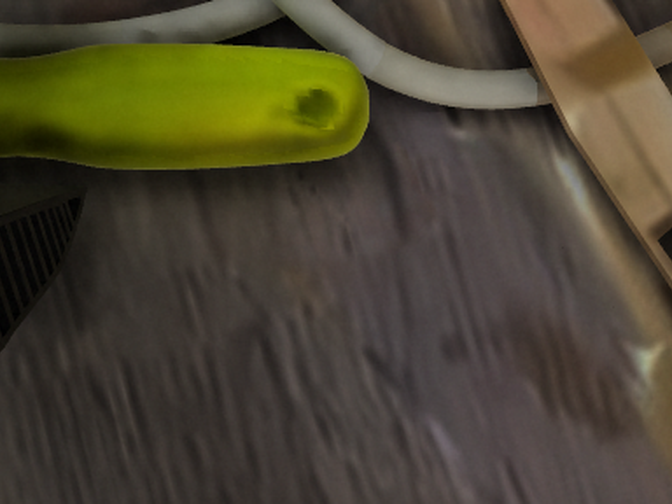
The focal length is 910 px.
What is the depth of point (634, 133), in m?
0.200
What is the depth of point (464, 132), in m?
0.211
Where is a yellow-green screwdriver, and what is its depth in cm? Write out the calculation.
Location: (58, 90)
Opposite edges: (155, 44), (155, 169)
Size in the image = 169 − 44 = 125 px
Actual size ≈ 2.5 cm
Distance from the camera = focal length × actual size / size in the image = 910 × 2.5 / 125 = 18.2 cm
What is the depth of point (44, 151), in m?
0.181
